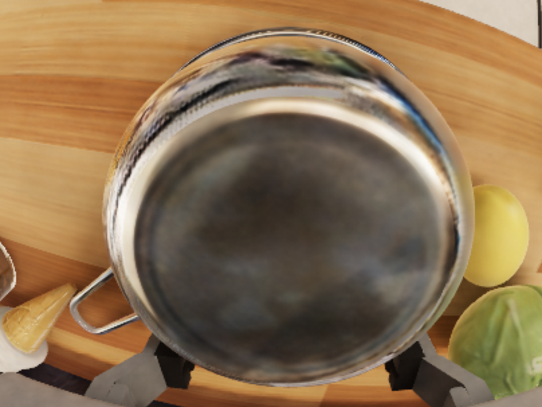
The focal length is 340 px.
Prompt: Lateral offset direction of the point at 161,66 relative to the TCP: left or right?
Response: left

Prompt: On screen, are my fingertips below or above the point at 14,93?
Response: below

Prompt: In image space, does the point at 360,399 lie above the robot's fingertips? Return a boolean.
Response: false

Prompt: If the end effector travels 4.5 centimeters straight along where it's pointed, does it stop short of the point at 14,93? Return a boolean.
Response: false

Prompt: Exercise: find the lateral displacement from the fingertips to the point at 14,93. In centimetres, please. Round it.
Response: 13 centimeters to the left

